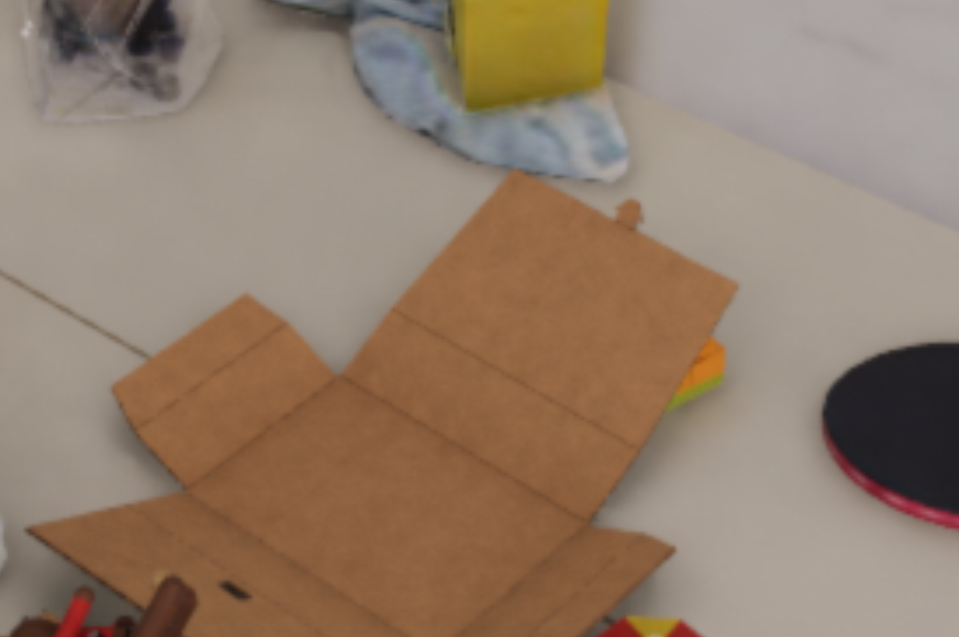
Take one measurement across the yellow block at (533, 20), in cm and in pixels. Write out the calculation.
Real size ~ 10.7 cm
Endpoints: (455, 33), (608, 8)
Apparent size = sqrt((608 - 455)**2 + (33 - 8)**2) = 155 px
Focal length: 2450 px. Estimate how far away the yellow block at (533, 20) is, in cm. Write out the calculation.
Depth = focal length * real size / apparent size = 2450 * 10.7 / 155 = 169.1 cm
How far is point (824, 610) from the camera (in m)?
1.337
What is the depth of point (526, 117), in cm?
165.4
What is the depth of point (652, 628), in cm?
116.1
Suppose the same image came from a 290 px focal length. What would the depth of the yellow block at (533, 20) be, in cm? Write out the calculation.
Depth = focal length * real size / apparent size = 290 * 10.7 / 155 = 20.0 cm
